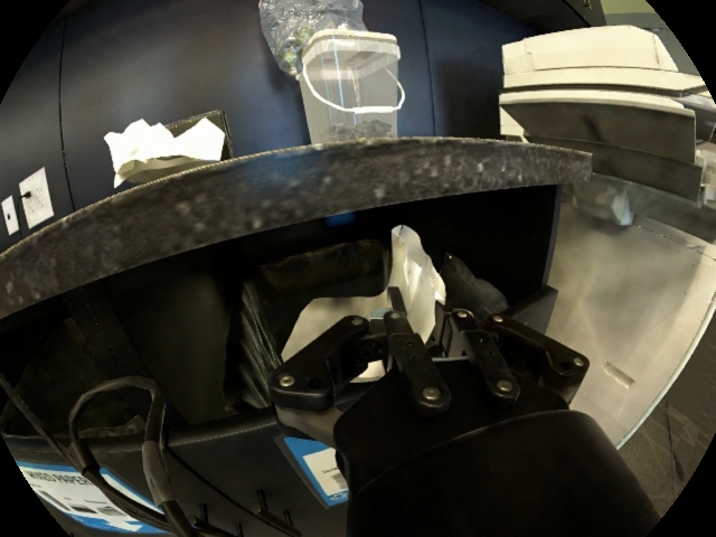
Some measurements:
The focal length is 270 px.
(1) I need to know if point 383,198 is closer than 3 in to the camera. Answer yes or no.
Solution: no
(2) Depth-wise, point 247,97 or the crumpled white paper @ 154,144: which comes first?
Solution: the crumpled white paper @ 154,144
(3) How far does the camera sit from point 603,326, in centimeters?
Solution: roughly 46.5 cm
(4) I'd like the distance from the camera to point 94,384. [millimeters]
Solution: roughly 378 mm
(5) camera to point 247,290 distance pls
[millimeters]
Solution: roughly 493 mm
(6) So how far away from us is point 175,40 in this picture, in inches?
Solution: roughly 16.1 in
